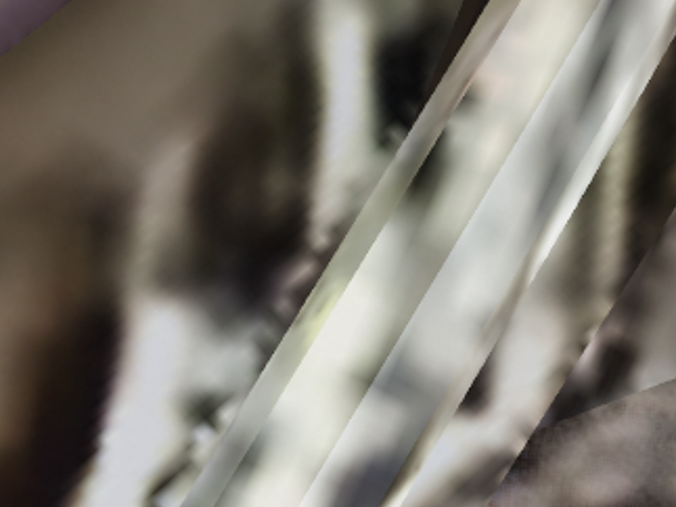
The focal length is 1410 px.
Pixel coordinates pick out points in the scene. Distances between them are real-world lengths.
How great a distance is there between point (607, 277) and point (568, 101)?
0.095 ft

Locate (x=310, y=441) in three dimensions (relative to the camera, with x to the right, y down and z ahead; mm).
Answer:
(-3, 20, 153)

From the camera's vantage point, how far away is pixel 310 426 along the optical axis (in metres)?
0.15

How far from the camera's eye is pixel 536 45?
16.3 centimetres

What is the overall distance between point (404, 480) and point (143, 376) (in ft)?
0.12

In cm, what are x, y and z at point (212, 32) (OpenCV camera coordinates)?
(-1.6, -2.8, 18.2)

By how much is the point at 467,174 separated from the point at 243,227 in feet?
0.11

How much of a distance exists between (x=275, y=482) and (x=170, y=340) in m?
0.03

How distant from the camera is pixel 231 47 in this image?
18.2 centimetres

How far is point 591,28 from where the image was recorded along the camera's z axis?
0.16m

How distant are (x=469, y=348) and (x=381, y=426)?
1.4 cm

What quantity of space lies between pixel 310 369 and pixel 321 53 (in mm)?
47

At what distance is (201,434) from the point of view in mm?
174

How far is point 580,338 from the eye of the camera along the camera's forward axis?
0.18 m

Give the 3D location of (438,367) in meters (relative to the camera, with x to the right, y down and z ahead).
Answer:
(0.011, 0.013, 0.157)

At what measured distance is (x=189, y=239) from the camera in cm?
17.8

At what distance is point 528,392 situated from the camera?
0.18 m

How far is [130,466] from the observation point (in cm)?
17.2
